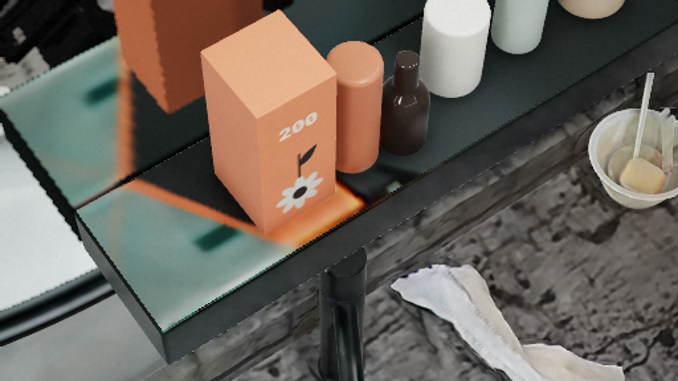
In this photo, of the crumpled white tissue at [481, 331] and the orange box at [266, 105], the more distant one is the crumpled white tissue.
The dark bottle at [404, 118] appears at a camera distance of 35 inches.
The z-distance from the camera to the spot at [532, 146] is 53 inches.
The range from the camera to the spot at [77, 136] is 33 inches.
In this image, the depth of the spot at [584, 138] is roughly 54 inches.
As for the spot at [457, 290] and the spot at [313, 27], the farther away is the spot at [457, 290].
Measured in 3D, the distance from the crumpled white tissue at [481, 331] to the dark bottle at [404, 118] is 18 inches.
